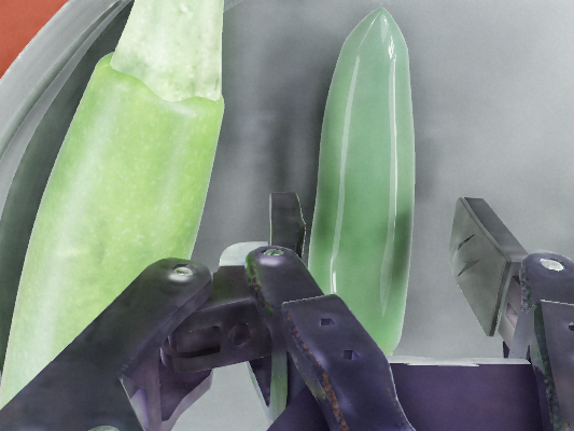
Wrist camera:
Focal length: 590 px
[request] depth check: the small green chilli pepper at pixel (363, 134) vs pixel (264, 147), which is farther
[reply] Pixel (264, 147).
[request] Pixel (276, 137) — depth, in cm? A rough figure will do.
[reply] 18cm.
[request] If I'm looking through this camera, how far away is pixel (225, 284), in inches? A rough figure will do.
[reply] 5in.
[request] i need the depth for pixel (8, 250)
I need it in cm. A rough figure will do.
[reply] 19cm.
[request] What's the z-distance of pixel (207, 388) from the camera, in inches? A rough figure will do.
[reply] 5in.
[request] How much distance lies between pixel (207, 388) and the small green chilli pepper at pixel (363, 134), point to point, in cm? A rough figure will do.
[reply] 8cm.
